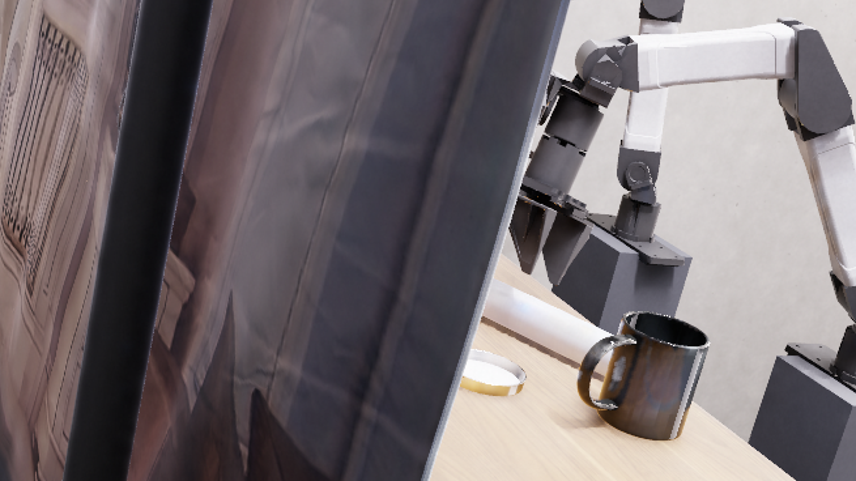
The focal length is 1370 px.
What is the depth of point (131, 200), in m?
0.518
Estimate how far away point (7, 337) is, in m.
1.146
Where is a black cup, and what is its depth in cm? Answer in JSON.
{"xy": [655, 394], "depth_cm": 135.6}
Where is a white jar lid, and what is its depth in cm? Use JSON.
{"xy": [478, 374], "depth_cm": 142.9}
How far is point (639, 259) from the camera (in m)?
2.049
